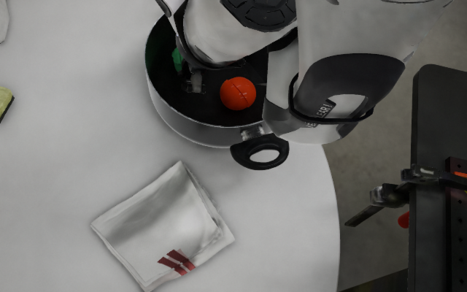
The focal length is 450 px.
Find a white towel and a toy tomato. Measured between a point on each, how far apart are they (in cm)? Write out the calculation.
White towel: at (167, 231), depth ≈ 65.4 cm
Toy tomato: at (241, 90), depth ≈ 71.5 cm
Difference across the image ≈ 23.8 cm
Depth difference = 71.5 - 65.4 = 6.1 cm
Distance = √(difference across the image² + depth difference²) = √(23.8² + 6.1²) = 24.6 cm
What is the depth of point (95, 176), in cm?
69.2
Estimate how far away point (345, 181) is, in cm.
153.7
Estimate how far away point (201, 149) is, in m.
0.727
